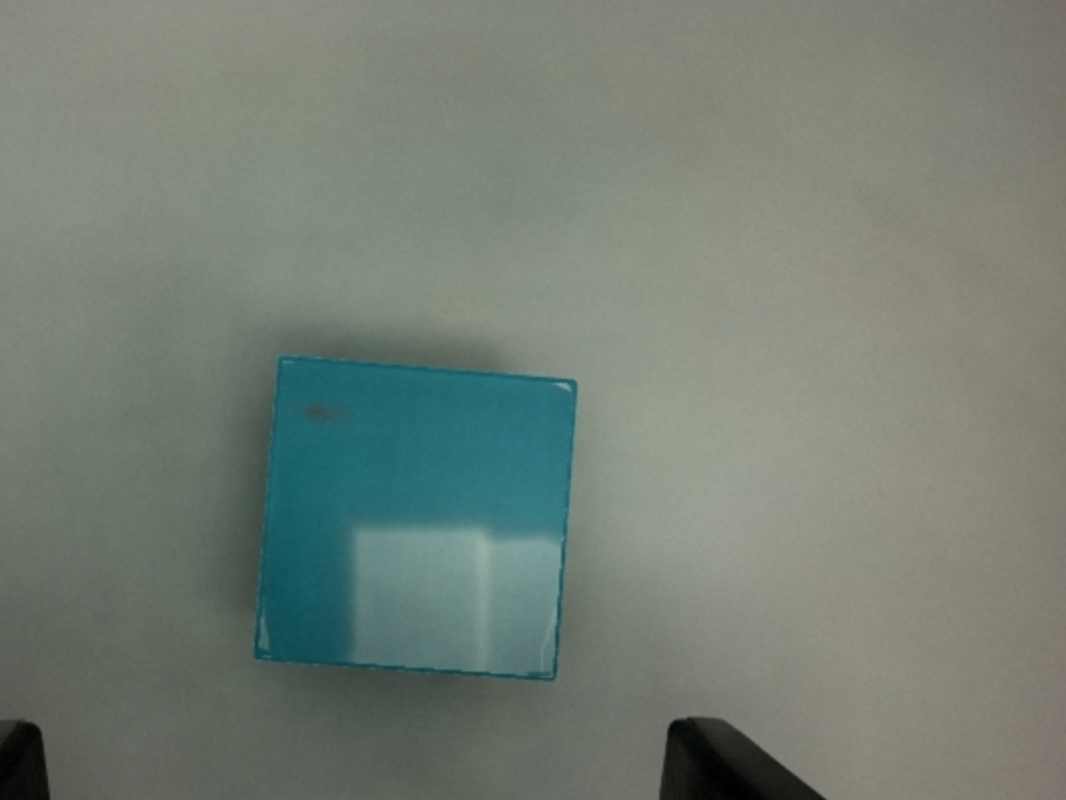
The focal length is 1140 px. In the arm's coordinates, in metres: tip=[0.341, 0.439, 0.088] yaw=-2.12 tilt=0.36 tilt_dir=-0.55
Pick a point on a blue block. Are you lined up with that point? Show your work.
Blue block: at (433, 510)
Where the gripper would land: (352, 679)
Error right in the image ≈ 0.009 m
Error up in the image ≈ 0.029 m
Image right, in the arm's axes = (cos(yaw), sin(yaw)) = (cos(-2.12), sin(-2.12)) = (-0.522, -0.853)
Image up, in the arm's axes = (-sin(yaw), cos(yaw)) = (0.853, -0.522)
Move = error right · image right + error up · image up = 0.009 · (-0.522, -0.853) + 0.029 · (0.853, -0.522) = (0.020, -0.023) m
Target = tip + move = (0.341, 0.439) + (0.020, -0.023) = (0.361, 0.416) m
Length of the move = √(0.020² + (-0.023)²) = 0.030 m
Lined up (within 0.02 m)? 0.030 ≥ 0.02, so no
